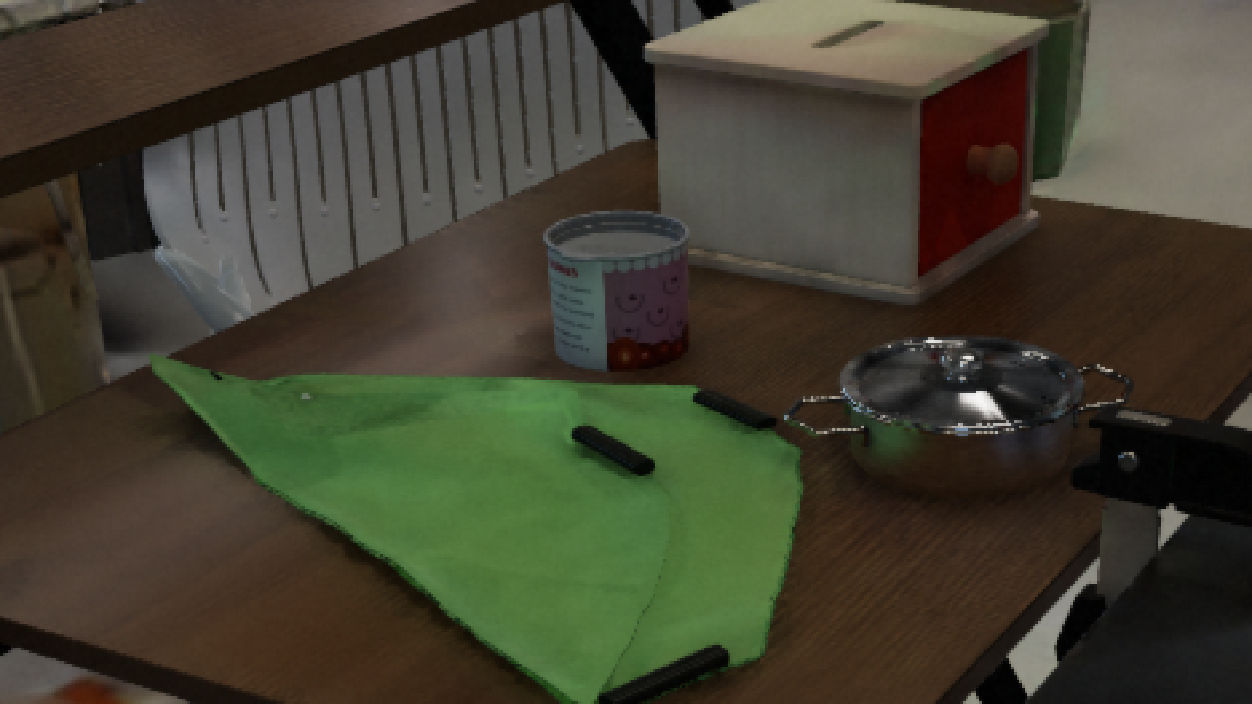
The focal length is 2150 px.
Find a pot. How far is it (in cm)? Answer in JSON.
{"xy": [1001, 469], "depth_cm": 84.1}
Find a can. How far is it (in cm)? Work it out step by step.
Pixel: (627, 303)
Edge pixels: (551, 312), (687, 306)
Size in the image = √((687 − 551)² + (312 − 306)²) = 136 px
Actual size ≈ 6.1 cm
Distance from the camera = focal length × actual size / size in the image = 2150 × 6.1 / 136 = 96.4 cm
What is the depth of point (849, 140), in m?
1.02
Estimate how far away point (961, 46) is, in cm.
104.8
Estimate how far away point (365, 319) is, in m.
1.03
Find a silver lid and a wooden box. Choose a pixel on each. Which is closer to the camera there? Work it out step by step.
Silver lid: at (988, 381), depth ≈ 86.2 cm
Wooden box: at (878, 137), depth ≈ 101.3 cm
Depths: 86.2 < 101.3
Closer: silver lid
